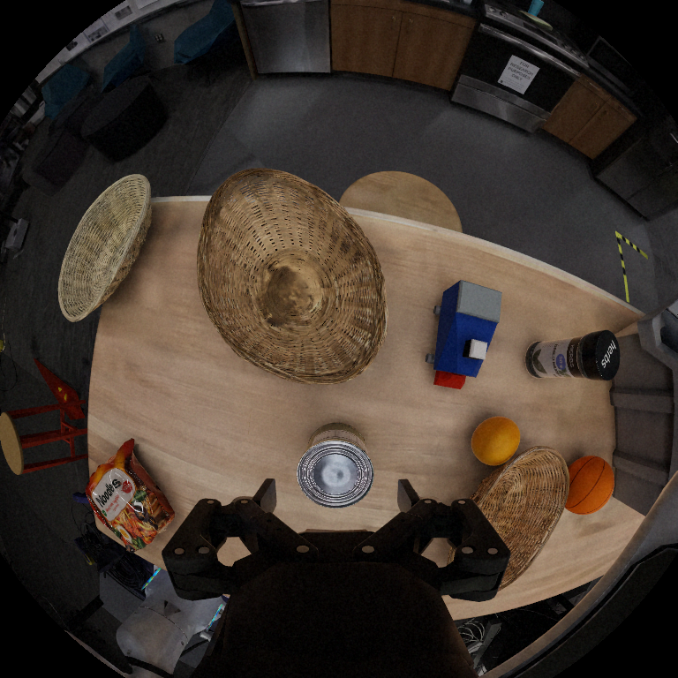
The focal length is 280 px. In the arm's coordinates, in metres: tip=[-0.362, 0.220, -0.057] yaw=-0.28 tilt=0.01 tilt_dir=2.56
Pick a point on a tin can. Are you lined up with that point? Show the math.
Tin can: pixel (326, 464)
Going straight down, the gripper lands at: (337, 468)
Offset right in the picture ~ -0.010 m
Offset up in the picture ~ 0.003 m
Picture right, in the arm's axes = (cos(yaw), sin(yaw)) = (cos(-0.28), sin(-0.28)) = (0.961, -0.276)
Picture up, in the arm's axes = (-sin(yaw), cos(yaw)) = (0.276, 0.961)
Move = offset right * picture right + offset up * picture up = -0.010 * (0.961, -0.276) + 0.003 * (0.276, 0.961) = (-0.009, 0.006) m
New position = tip + move = (-0.362, 0.220) + (-0.009, 0.006) = (-0.371, 0.226) m
Distance to move = sqrt((-0.009)**2 + 0.006**2) = 0.011 m
Lined up (within 0.02 m)? 0.011 < 0.02, so yes
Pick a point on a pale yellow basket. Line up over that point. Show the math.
Pale yellow basket: pixel (101, 286)
Going straight down, the gripper lands at: (337, 468)
Offset right in the picture ~ -0.368 m
Offset up in the picture ~ 0.199 m
Picture right, in the arm's axes = (cos(yaw), sin(yaw)) = (cos(-0.28), sin(-0.28)) = (0.961, -0.276)
Picture up, in the arm's axes = (-sin(yaw), cos(yaw)) = (0.276, 0.961)
Move = offset right * picture right + offset up * picture up = -0.368 * (0.961, -0.276) + 0.199 * (0.276, 0.961) = (-0.299, 0.293) m
New position = tip + move = (-0.362, 0.220) + (-0.299, 0.293) = (-0.661, 0.513) m
Distance to move = sqrt((-0.299)**2 + 0.293**2) = 0.419 m
Lined up to begin with (within 0.02 m)? 0.419 >= 0.02, so no
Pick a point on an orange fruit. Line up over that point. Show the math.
Orange fruit: pixel (485, 443)
Going straight down, the gripper lands at: (337, 468)
Offset right in the picture ~ 0.155 m
Offset up in the picture ~ 0.005 m
Picture right, in the arm's axes = (cos(yaw), sin(yaw)) = (cos(-0.28), sin(-0.28)) = (0.961, -0.276)
Picture up, in the arm's axes = (-sin(yaw), cos(yaw)) = (0.276, 0.961)
Move = offset right * picture right + offset up * picture up = 0.155 * (0.961, -0.276) + 0.005 * (0.276, 0.961) = (0.150, -0.038) m
New position = tip + move = (-0.362, 0.220) + (0.150, -0.038) = (-0.212, 0.182) m
Distance to move = sqrt(0.150**2 + (-0.038)**2) = 0.155 m
Lined up to begin with (within 0.02 m)? 0.155 >= 0.02, so no
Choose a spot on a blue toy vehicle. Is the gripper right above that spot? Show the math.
Blue toy vehicle: pixel (479, 318)
Going straight down, the gripper lands at: (337, 468)
Offset right in the picture ~ 0.137 m
Offset up in the picture ~ 0.134 m
Picture right, in the arm's axes = (cos(yaw), sin(yaw)) = (cos(-0.28), sin(-0.28)) = (0.961, -0.276)
Picture up, in the arm's axes = (-sin(yaw), cos(yaw)) = (0.276, 0.961)
Move = offset right * picture right + offset up * picture up = 0.137 * (0.961, -0.276) + 0.134 * (0.276, 0.961) = (0.169, 0.091) m
New position = tip + move = (-0.362, 0.220) + (0.169, 0.091) = (-0.193, 0.311) m
Distance to move = sqrt(0.169**2 + 0.091**2) = 0.192 m
Lined up (within 0.02 m)? 0.192 >= 0.02, so no
